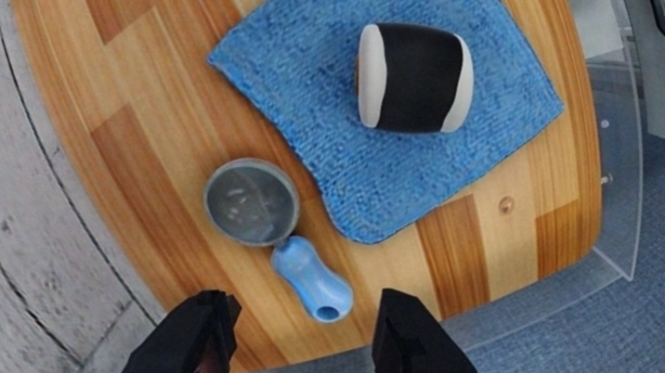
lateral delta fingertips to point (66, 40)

11.4cm left

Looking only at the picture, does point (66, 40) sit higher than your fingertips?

yes

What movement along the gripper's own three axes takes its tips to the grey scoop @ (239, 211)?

2.7cm left, then 2.0cm up, then 4.8cm forward

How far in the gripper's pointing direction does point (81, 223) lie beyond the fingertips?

about 4.4cm

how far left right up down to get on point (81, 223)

10.9cm left, then 1.7cm up

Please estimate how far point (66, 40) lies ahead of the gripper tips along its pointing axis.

about 5.7cm

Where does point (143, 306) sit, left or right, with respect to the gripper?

left

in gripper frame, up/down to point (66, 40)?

10.8cm up

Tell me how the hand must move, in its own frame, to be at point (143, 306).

8.6cm left, then 3.4cm down, then 4.7cm forward

